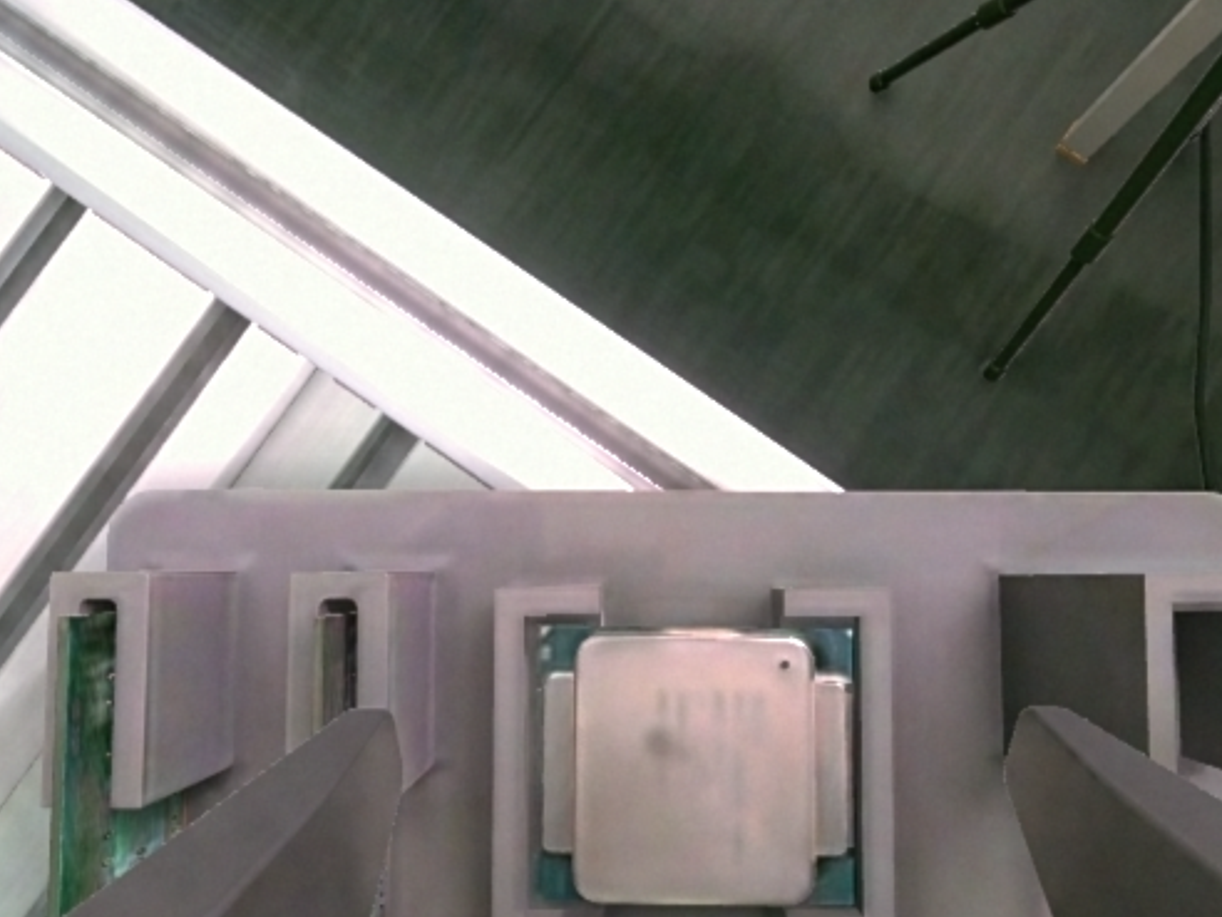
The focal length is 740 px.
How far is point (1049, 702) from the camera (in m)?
0.118
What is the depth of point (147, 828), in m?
0.121
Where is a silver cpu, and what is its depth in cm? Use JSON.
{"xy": [716, 746], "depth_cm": 11.8}
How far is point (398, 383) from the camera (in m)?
0.143
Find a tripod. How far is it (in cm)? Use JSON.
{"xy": [1168, 145], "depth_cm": 66.6}
